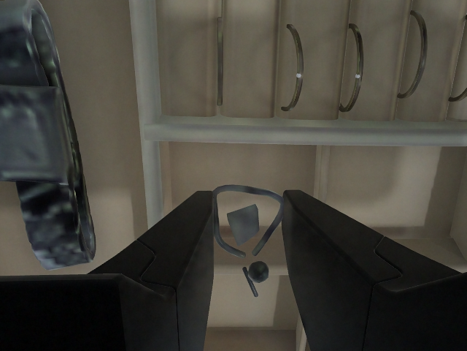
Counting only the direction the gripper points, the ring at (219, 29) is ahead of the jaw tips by 0.5 inches.
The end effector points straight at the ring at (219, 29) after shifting 0.2 inches left and 1.7 inches up.
